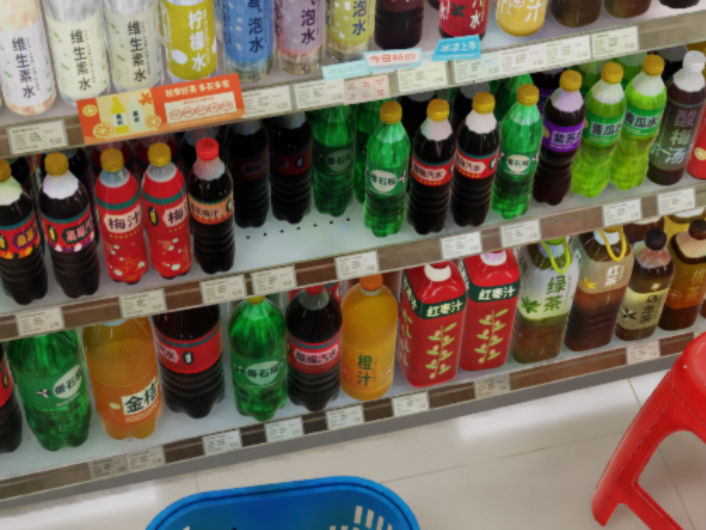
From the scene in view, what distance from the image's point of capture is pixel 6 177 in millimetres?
1840

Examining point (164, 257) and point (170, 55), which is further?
point (164, 257)

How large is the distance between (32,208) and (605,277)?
931 millimetres

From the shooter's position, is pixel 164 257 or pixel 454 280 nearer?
pixel 164 257

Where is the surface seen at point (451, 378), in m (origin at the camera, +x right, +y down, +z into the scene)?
(0.165, 0.190, 2.436)

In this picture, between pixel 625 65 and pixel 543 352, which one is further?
pixel 543 352

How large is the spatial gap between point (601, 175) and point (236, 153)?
1.784 feet

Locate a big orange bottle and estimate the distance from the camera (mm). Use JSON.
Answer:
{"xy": [132, 402], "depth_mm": 2256}

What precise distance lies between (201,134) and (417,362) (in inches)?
24.55

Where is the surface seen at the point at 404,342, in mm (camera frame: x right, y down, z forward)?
(85, 127, 2384)

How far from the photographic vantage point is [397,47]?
1.83 metres

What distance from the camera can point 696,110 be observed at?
206.7cm

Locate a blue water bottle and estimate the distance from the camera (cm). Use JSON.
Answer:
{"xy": [244, 40], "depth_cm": 173.8}

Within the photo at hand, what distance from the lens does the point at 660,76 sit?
202.9 centimetres

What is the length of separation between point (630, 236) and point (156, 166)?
90.3cm

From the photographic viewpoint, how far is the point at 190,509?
217.2 centimetres

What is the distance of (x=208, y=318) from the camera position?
7.197 feet

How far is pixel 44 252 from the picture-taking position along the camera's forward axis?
6.749 feet

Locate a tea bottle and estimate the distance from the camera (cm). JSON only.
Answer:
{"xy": [574, 10], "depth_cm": 185.3}

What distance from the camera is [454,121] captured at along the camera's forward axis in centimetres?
206.4
